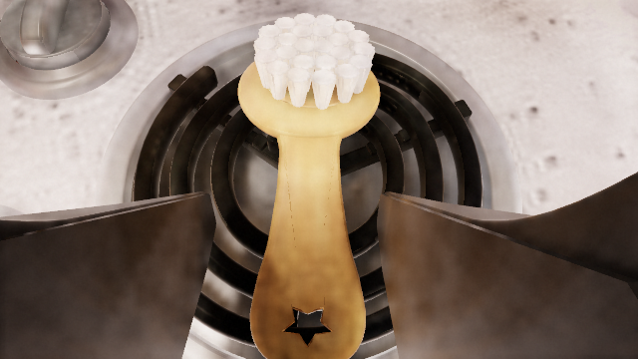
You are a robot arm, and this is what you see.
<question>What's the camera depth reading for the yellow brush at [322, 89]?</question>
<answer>11.8 centimeters.</answer>
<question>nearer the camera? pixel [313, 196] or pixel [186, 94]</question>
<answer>Pixel [313, 196].</answer>
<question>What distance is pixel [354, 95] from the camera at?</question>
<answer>13.0 centimeters.</answer>
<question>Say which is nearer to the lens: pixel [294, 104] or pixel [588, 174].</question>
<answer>Pixel [294, 104].</answer>
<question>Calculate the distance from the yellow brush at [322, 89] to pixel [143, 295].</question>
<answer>6.6 centimeters.</answer>
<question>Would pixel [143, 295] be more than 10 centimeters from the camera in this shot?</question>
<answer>Nope.</answer>
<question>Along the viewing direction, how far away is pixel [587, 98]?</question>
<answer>17.0 centimeters.</answer>
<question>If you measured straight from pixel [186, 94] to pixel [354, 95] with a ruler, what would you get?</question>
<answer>5.6 centimeters.</answer>
